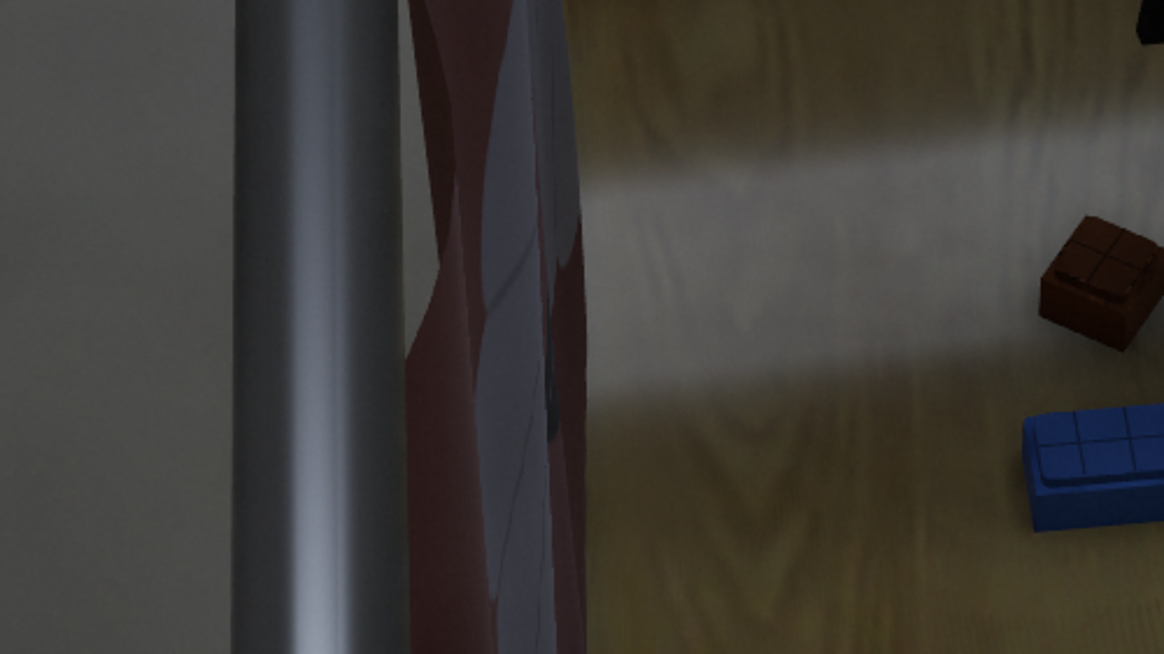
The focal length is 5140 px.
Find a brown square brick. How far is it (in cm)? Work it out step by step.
Position in the image: (1111, 303)
Opposite edges: (1079, 332), (1130, 230)
Size in the image = √((1130 − 1079)² + (332 − 230)²) = 114 px
Real size ≈ 3.7 cm
Distance from the camera = focal length × real size ÷ size in the image = 5140 × 3.7 ÷ 114 = 166.8 cm
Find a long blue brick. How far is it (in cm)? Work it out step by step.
Position in the image: (1109, 457)
Opposite edges: (1123, 407), (1133, 523)
Size in the image = √((1133 − 1123)² + (523 − 407)²) = 116 px
Real size ≈ 3.7 cm
Distance from the camera = focal length × real size ÷ size in the image = 5140 × 3.7 ÷ 116 = 163.9 cm
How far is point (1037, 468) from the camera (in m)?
1.616
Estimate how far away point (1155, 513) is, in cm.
162.4
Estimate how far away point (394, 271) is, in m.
0.542
